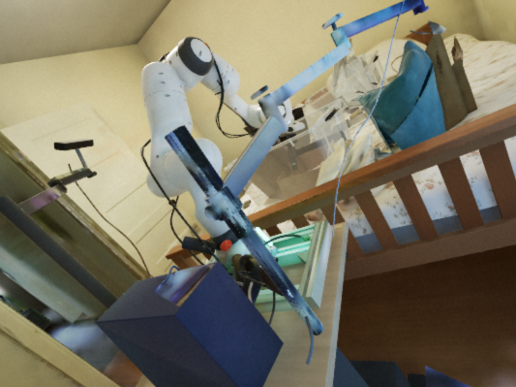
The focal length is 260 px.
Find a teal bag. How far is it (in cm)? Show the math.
Location: (431, 82)
Edges: (373, 123), (462, 55)
Size in the image = √((462 - 373)² + (123 - 55)²) = 112 px
Physical size ≈ 35.9 cm
Distance from the camera = focal length · physical size / size in the image = 260 · 35.9 / 112 = 83.3 cm
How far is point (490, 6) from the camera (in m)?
1.777
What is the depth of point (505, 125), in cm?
57.1
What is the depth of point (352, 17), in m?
2.335
